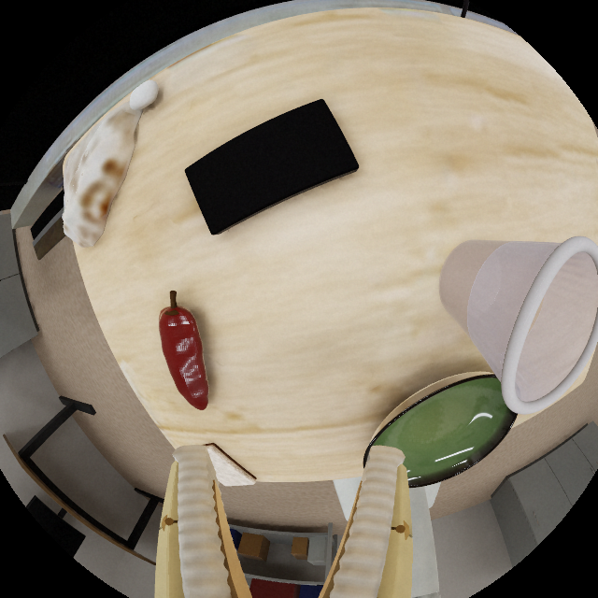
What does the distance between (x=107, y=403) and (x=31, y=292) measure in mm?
951

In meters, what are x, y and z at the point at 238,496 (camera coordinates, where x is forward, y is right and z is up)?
(1.137, -0.395, -1.295)

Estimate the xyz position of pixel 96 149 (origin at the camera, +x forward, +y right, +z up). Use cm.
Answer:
(14.0, -20.2, 14.9)

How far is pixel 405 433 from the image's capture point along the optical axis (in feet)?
0.765

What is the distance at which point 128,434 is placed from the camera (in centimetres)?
108.4

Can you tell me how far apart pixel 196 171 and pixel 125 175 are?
0.338 feet

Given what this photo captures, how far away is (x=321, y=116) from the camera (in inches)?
5.42

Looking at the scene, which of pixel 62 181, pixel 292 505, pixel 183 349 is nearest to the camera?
pixel 183 349

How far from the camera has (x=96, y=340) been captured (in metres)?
0.841

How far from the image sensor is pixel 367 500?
0.056 meters

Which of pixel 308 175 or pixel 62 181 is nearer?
pixel 308 175

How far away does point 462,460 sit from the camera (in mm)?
217

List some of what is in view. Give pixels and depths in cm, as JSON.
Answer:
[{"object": "red pepper", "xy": [192, 366], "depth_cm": 20.7}, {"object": "translucent plastic cup", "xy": [549, 335], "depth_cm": 10.5}]

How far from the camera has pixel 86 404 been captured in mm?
1069

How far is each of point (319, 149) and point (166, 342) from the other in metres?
0.207

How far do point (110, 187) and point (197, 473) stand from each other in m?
0.264

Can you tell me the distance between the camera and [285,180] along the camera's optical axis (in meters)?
0.157

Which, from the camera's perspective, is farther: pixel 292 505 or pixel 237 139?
pixel 292 505
